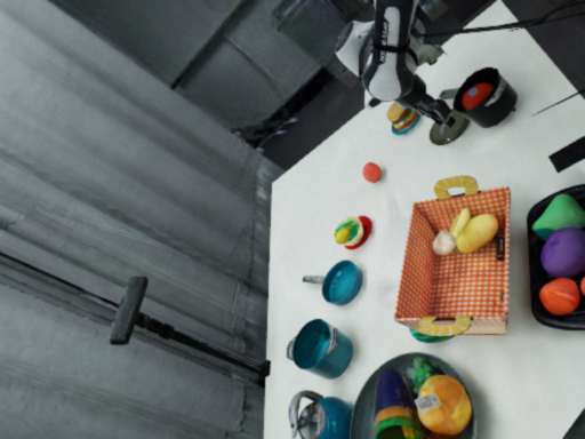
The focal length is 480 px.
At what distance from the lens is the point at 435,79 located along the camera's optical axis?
1331 millimetres

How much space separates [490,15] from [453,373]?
0.980m

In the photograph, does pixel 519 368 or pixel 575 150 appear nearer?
pixel 519 368

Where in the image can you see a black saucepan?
[483,113]

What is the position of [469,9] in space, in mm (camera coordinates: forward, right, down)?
(2727, 1007, -1196)

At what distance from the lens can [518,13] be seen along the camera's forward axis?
8.034ft

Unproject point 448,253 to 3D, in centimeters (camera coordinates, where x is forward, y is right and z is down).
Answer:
(90.7, 29.6, 6.4)

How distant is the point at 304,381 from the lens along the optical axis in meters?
1.105

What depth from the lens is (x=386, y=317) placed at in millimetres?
1020

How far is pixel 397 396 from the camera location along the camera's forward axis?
0.823 m

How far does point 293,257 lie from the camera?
140.4 centimetres

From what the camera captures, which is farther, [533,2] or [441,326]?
[533,2]

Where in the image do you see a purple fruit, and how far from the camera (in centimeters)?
[566,245], 73.3 centimeters

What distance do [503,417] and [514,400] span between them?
3.2cm

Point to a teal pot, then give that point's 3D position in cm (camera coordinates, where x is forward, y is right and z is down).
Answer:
[334, 353], at (99.3, 8.7, 27.9)

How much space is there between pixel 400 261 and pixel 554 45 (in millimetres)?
1669

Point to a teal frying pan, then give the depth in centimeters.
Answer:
(334, 289), 118.9 centimeters

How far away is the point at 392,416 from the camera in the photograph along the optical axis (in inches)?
31.20

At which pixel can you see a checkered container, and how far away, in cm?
(422, 300), 86.8 cm

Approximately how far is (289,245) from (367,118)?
1.527 ft

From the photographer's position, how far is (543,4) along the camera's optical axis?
2.342 m

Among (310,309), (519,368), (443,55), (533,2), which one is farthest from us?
(533,2)
